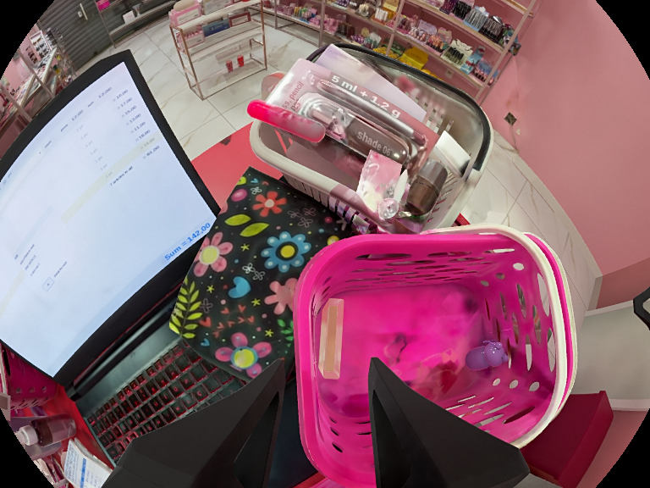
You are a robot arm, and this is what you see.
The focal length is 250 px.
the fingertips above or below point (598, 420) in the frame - above
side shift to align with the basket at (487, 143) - right by 0.13 m
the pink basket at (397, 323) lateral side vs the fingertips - right
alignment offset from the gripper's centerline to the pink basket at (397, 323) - right by 0.07 m, then down by 0.07 m
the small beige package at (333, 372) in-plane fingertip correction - right by 0.00 m, then down by 0.05 m
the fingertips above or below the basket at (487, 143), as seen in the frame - below
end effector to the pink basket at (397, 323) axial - 0.14 m
